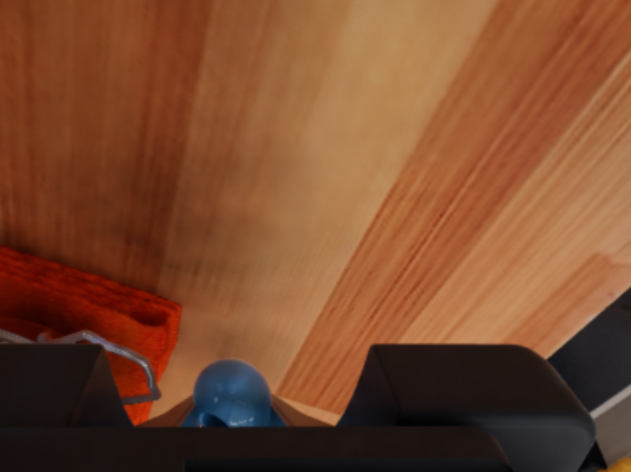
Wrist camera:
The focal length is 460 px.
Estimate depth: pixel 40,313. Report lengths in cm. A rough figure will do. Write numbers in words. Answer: seventeen centimetres
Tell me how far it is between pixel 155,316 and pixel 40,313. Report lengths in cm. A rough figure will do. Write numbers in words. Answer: five centimetres
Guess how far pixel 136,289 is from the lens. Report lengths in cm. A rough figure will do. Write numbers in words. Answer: seventeen centimetres
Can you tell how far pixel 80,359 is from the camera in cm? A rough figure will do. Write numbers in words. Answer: five centimetres
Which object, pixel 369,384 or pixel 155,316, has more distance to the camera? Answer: pixel 155,316
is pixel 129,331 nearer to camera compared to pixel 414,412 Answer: no
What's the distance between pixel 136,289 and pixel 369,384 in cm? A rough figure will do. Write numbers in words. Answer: fourteen centimetres
